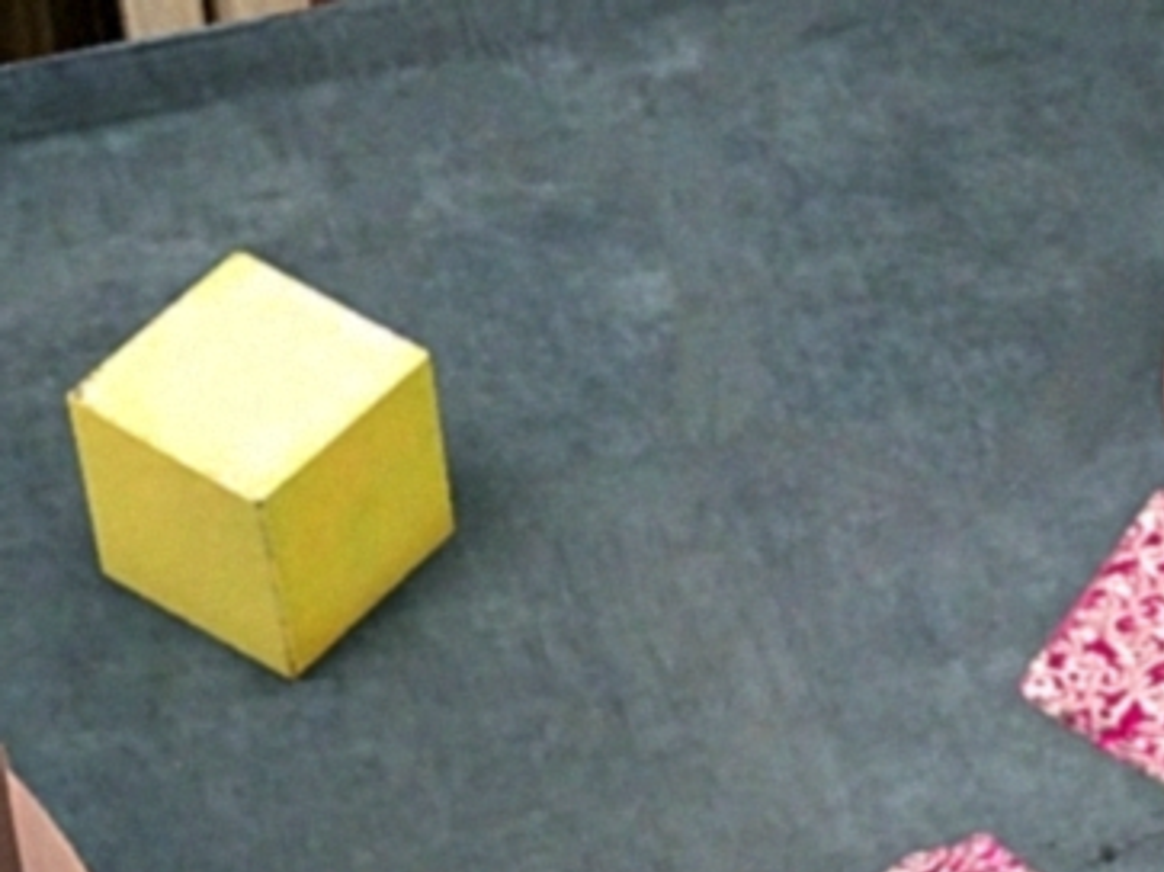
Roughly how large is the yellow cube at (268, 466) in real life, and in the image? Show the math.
Physical size: about 9.8 cm
Edge pixels: (143, 330), (385, 592)
Size in the image = sqrt((385 - 143)^2 + (592 - 330)^2) = 357 px
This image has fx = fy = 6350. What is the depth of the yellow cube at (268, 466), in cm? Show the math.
Depth = focal length * physical size / size in the image = 6350 * 9.8 / 357 = 174.3 cm
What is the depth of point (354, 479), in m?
1.717
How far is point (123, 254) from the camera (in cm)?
185.0
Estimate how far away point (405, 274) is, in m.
1.844
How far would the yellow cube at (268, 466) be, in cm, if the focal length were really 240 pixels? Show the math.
Depth = focal length * physical size / size in the image = 240 * 9.8 / 357 = 6.6 cm
